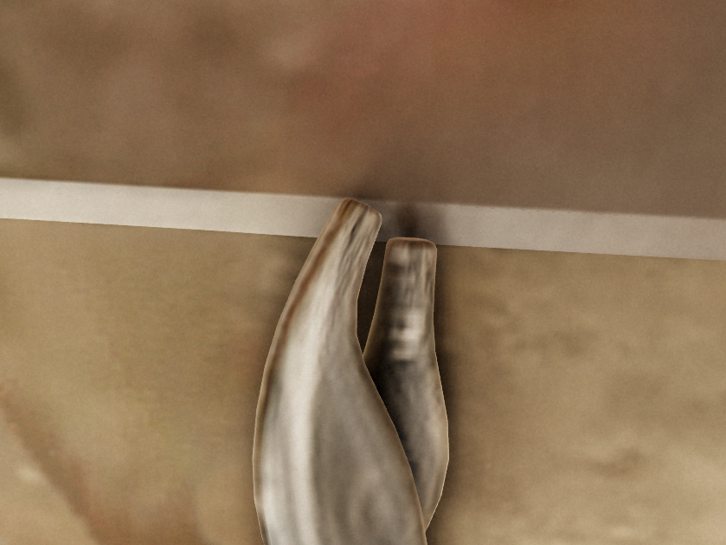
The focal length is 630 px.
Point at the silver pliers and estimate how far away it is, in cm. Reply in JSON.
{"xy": [327, 490], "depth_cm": 8.4}
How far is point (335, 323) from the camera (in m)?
0.08
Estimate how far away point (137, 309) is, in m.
0.10
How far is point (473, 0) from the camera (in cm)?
8.2
